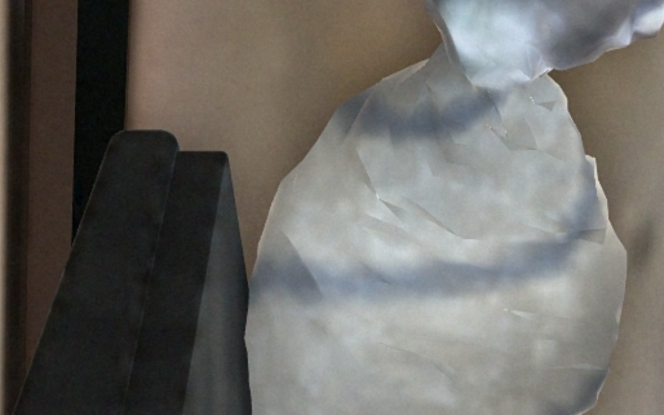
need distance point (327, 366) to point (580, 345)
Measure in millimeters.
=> 16 mm
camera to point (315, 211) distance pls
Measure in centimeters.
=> 9.1 cm
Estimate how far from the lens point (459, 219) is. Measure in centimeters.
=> 8.6 cm
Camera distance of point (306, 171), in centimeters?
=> 9.3 cm
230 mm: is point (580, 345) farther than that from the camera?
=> No
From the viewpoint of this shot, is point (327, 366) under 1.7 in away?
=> No
